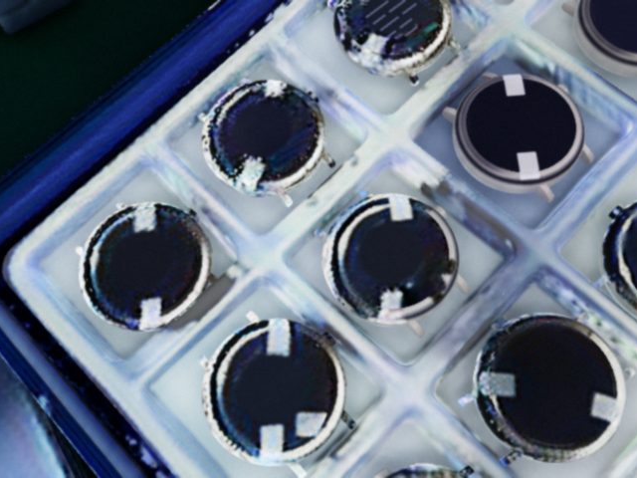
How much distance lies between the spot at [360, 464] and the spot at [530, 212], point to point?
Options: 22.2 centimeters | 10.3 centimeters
10.3 centimeters
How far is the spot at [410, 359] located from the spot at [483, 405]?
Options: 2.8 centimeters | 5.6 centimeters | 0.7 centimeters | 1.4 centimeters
2.8 centimeters
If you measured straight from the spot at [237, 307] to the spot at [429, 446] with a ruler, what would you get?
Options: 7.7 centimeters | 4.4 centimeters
7.7 centimeters
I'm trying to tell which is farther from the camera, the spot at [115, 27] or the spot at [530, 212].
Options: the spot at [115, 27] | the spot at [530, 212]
the spot at [115, 27]
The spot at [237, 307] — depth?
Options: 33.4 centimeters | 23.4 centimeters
23.4 centimeters
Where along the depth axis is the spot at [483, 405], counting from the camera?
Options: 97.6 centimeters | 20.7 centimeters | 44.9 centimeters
20.7 centimeters
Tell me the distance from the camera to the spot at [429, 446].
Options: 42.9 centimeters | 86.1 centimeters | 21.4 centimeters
21.4 centimeters
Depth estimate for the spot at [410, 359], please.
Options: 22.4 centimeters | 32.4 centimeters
22.4 centimeters
